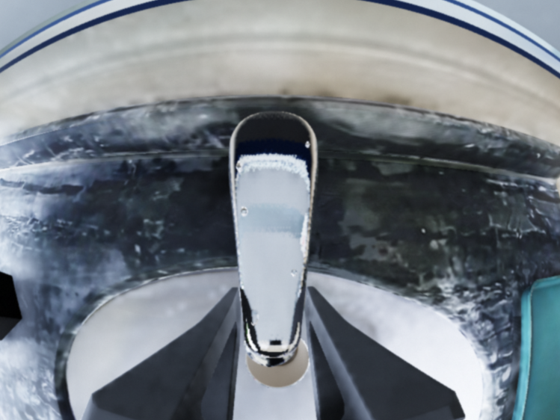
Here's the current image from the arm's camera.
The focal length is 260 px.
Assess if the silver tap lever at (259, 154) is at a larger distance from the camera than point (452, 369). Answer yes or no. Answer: No
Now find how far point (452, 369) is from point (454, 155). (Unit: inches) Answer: 10.6 in
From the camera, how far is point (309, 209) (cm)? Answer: 11.8 cm
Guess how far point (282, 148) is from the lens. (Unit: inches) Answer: 5.0 in
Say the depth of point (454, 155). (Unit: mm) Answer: 250 mm
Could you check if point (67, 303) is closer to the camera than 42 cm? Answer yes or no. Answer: Yes
